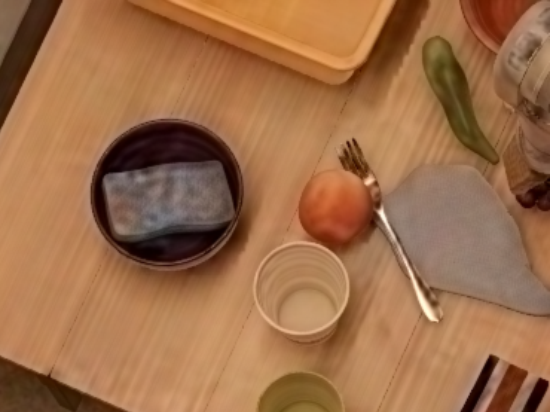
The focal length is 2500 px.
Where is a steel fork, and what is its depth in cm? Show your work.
Location: (431, 313)
Edge pixels: (350, 155), (435, 322)
Size in the image = √((435 - 350)² + (322 - 155)²) = 187 px
Real size ≈ 18.1 cm
Distance from the camera = focal length × real size / size in the image = 2500 × 18.1 / 187 = 242.0 cm
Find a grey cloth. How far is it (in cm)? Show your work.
Location: (477, 235)
Edge pixels: (420, 165), (500, 306)
Size in the image = √((500 - 420)² + (306 - 165)²) = 162 px
Real size ≈ 15.8 cm
Distance from the camera = focal length × real size / size in the image = 2500 × 15.8 / 162 = 243.8 cm
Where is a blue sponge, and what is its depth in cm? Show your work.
Location: (171, 197)
Edge pixels: (105, 209), (230, 192)
Size in the image = √((230 - 105)² + (209 - 192)²) = 126 px
Real size ≈ 12.0 cm
Distance from the camera = focal length × real size / size in the image = 2500 × 12.0 / 126 = 238.1 cm
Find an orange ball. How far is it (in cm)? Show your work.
Location: (332, 206)
Edge pixels: (299, 206), (373, 206)
Size in the image = 373 - 299 = 74 px
Real size ≈ 6.9 cm
Distance from the camera = focal length × real size / size in the image = 2500 × 6.9 / 74 = 233.1 cm
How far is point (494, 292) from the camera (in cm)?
235.2
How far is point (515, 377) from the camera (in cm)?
219.7
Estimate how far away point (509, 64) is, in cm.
203.5
